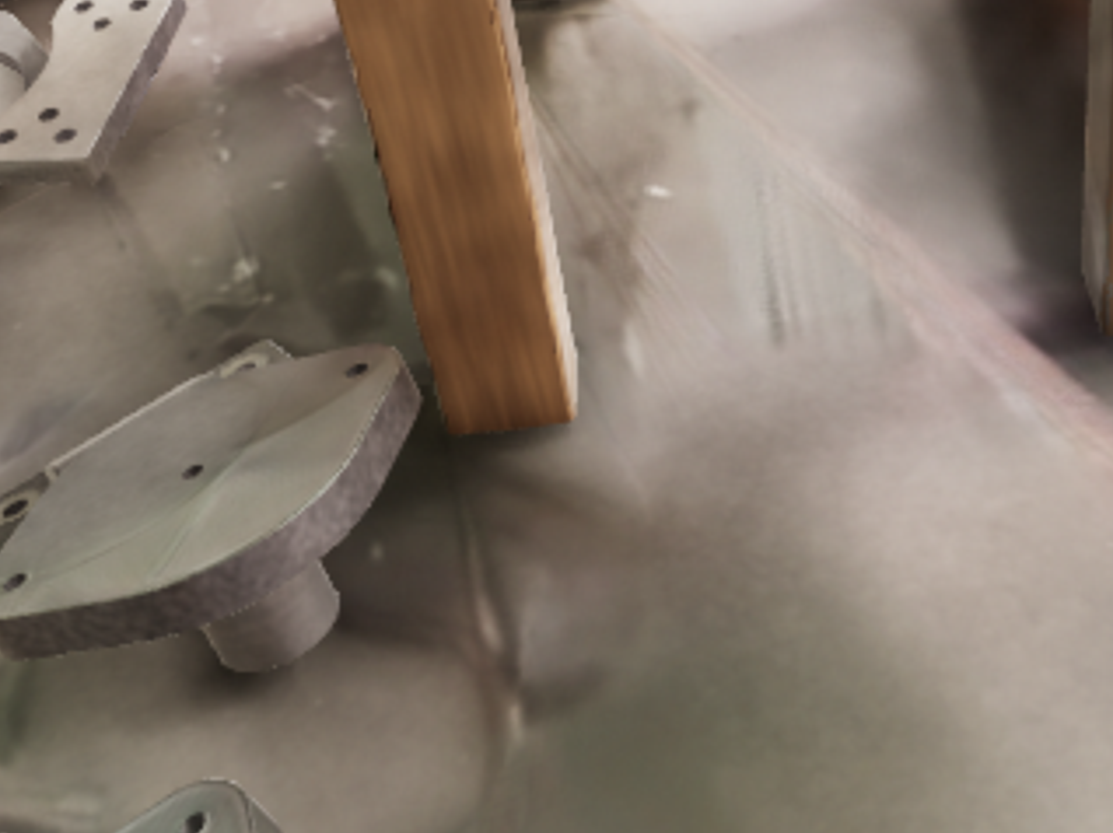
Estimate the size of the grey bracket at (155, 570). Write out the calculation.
Actual size ≈ 16.3 cm
Opposite edges: (10, 658), (415, 415)
Size in pixels = √((415 − 10)² + (658 − 415)²) = 472 px
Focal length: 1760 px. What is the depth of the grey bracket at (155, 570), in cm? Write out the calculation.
Distance from the camera = focal length × actual size ÷ size in pixels = 1760 × 16.3 ÷ 472 = 60.8 cm
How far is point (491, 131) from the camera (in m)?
0.637
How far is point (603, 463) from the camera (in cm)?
72.0
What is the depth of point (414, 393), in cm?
66.0
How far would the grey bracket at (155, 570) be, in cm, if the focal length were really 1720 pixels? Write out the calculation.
Distance from the camera = focal length × actual size ÷ size in pixels = 1720 × 16.3 ÷ 472 = 59.4 cm
